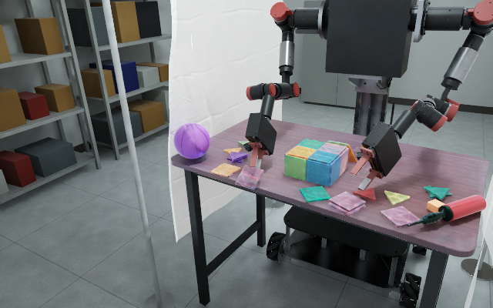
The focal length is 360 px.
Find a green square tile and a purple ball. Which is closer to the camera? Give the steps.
Green square tile: pixel (310, 196), depth ≈ 106.4 cm
Purple ball: pixel (187, 144), depth ≈ 127.0 cm
Comparison: 106.4 < 127.0
Closer to the camera: green square tile
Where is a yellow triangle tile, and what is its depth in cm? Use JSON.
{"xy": [394, 196], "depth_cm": 105.0}
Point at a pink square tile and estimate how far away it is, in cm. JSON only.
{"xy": [246, 177], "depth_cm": 116.6}
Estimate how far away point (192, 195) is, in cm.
140.2
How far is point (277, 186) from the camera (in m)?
1.139
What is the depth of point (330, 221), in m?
1.689
